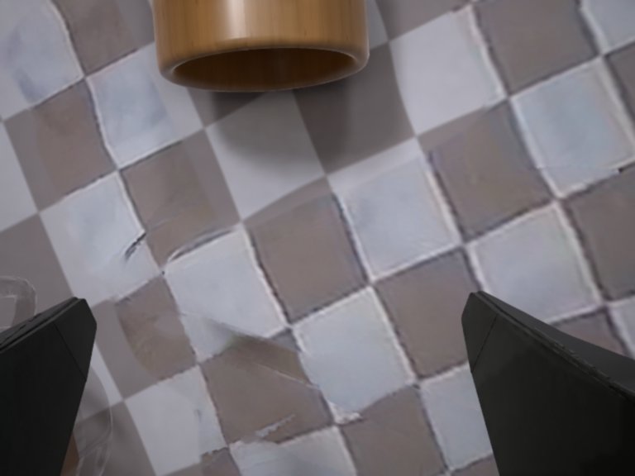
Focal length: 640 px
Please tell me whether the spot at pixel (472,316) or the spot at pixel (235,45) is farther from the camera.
spot at pixel (235,45)

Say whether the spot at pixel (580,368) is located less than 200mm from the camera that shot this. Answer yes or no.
Yes

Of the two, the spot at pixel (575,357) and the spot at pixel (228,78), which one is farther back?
spot at pixel (228,78)

